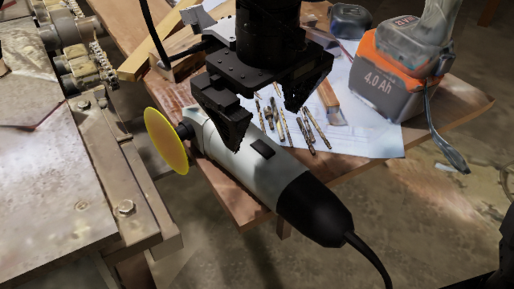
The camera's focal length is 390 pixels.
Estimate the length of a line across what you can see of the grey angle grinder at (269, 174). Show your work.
Actual size ≈ 28.5 cm
Edge pixels: (144, 111), (352, 217)
Size in the image = √((352 − 144)² + (217 − 111)²) = 233 px
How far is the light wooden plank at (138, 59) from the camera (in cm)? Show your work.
Actual size ≈ 3.8 cm
Edge pixels: (131, 53), (147, 68)
Size in the image = √((147 − 131)² + (68 − 53)²) = 22 px
Depth = focal length × actual size / size in the image = 390 × 3.8 / 22 = 67.4 cm
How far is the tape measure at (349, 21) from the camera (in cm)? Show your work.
Actual size ≈ 8.1 cm
Edge pixels: (329, 19), (371, 24)
Size in the image = √((371 − 329)² + (24 − 19)²) = 42 px
Depth = focal length × actual size / size in the image = 390 × 8.1 / 42 = 75.2 cm
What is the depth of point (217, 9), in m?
0.771
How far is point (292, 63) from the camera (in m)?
0.359
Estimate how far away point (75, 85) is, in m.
0.757
